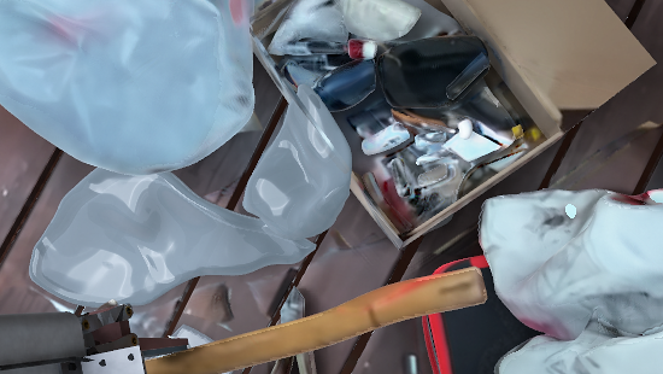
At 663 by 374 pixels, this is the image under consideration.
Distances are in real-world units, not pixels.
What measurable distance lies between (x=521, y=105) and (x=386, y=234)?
15.1cm

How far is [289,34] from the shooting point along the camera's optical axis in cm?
110.3

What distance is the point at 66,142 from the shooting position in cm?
102.6

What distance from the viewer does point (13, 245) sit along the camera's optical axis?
1138 mm

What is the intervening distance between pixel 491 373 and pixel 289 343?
210 millimetres

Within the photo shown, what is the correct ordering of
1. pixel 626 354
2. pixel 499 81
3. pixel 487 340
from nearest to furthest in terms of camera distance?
pixel 626 354
pixel 487 340
pixel 499 81

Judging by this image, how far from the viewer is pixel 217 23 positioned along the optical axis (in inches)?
39.91

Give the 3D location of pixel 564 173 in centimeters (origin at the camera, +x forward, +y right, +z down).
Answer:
(114.5, 18.8, -1.1)

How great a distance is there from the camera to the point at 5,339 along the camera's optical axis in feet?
2.44

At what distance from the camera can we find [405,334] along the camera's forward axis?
1129mm

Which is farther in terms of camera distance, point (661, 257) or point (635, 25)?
point (635, 25)

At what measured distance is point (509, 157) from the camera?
114.2 cm

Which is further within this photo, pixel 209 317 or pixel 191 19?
pixel 209 317

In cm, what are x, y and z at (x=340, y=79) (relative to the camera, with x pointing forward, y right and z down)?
(109.5, 0.7, -8.3)

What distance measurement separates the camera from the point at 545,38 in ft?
3.55

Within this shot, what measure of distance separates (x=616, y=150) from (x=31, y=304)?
484 millimetres

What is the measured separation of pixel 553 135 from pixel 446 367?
0.635 feet
